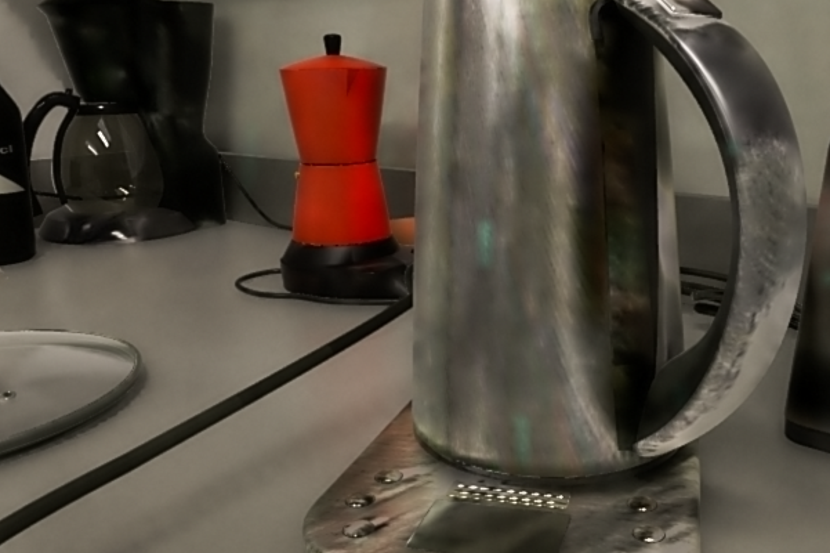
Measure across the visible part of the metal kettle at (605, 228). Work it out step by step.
Actual size ≈ 17.7 cm
Edges: (414, 226), (806, 231)
Apparent size = √((806 - 414)² + (231 - 226)²) = 392 px
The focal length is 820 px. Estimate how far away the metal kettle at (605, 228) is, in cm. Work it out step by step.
Distance = focal length × actual size / apparent size = 820 × 17.7 / 392 = 37.0 cm
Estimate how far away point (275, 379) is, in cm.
42.7
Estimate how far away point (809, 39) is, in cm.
65.7
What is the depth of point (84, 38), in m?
1.071
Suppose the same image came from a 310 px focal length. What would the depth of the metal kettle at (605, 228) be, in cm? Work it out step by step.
Distance = focal length × actual size / apparent size = 310 × 17.7 / 392 = 14.0 cm
